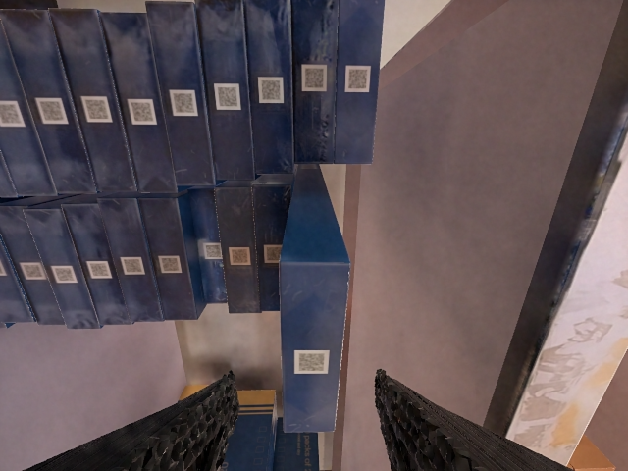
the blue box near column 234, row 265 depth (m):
0.193
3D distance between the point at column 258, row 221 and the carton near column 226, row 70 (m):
0.093
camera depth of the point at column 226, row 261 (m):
0.192
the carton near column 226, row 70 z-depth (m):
0.154
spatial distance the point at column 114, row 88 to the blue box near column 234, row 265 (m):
0.130
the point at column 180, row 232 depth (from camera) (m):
0.185
